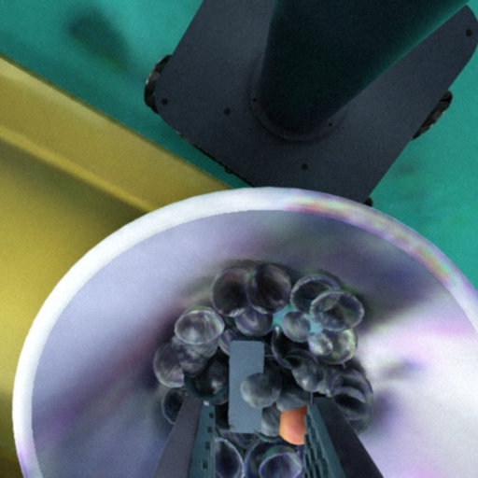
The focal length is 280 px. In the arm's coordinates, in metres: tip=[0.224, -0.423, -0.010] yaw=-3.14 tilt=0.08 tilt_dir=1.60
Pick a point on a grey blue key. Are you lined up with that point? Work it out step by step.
Grey blue key: at (242, 353)
Spot straight below the gripper: (254, 386)
Error right in the picture ≈ -0.004 m
Error up in the picture ≈ 0.010 m
Picture right, in the arm's axes = (cos(yaw), sin(yaw)) = (cos(-3.14), sin(-3.14)) = (-1.000, -0.002)
Picture up, in the arm's axes = (-sin(yaw), cos(yaw)) = (0.002, -1.000)
Move = error right · picture right + error up · picture up = -0.004 · (-1.000, -0.002) + 0.010 · (0.002, -1.000) = (0.004, -0.010) m
New position = tip + move = (0.224, -0.423) + (0.004, -0.010) = (0.228, -0.433) m
Distance to move = √(0.004² + (-0.010)²) = 0.011 m
Lined up (within 0.02 m)? 0.011 < 0.02, so yes
